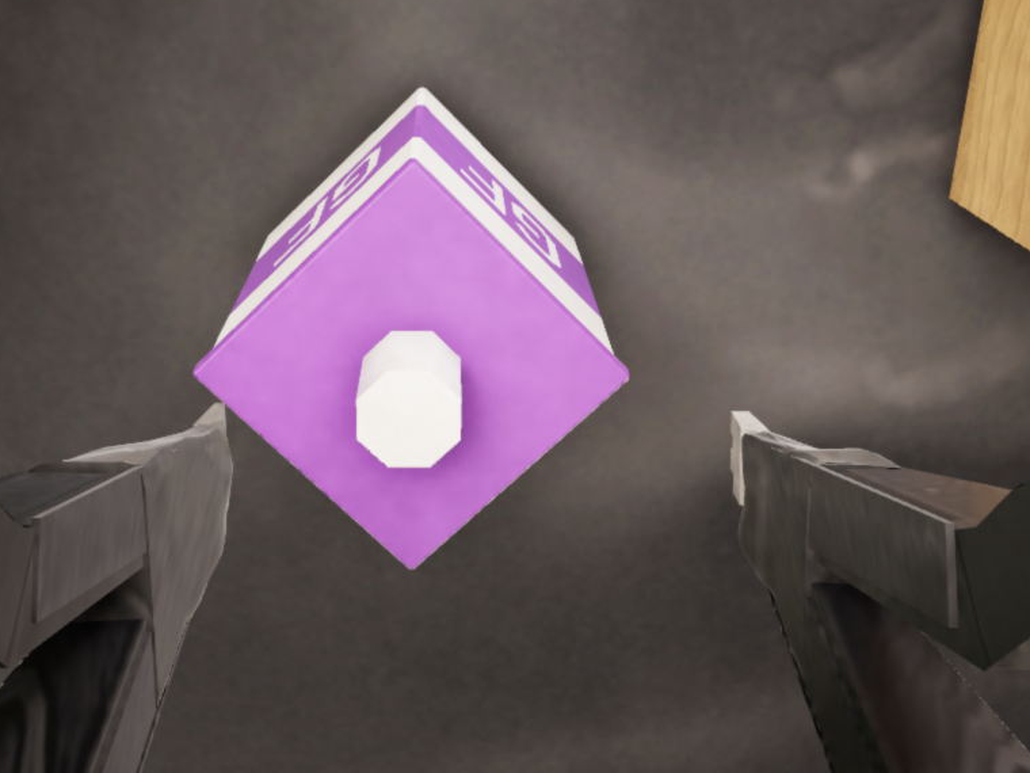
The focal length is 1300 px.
width of the purple white carton:
5 cm
distance camera to the purple white carton:
20 cm
